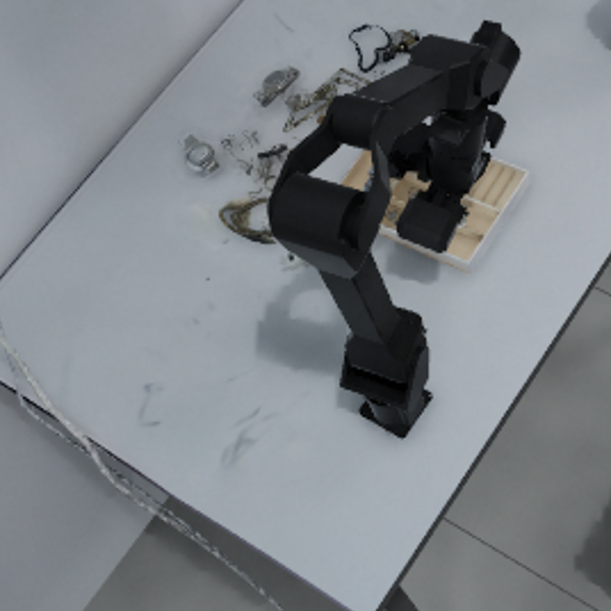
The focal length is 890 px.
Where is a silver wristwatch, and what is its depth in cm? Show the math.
Position in the image: (272, 83)
Endpoints: (255, 104), (293, 66)
Span in pixels = √((293 - 255)² + (104 - 66)²) = 54 px
True span ≈ 8.1 cm
Distance = focal length × true span / span in pixels = 890 × 8.1 / 54 = 133.5 cm
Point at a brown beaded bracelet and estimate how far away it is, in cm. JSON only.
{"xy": [235, 215], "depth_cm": 120.2}
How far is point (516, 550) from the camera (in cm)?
171.3
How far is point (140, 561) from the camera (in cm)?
182.6
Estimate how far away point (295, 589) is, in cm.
175.1
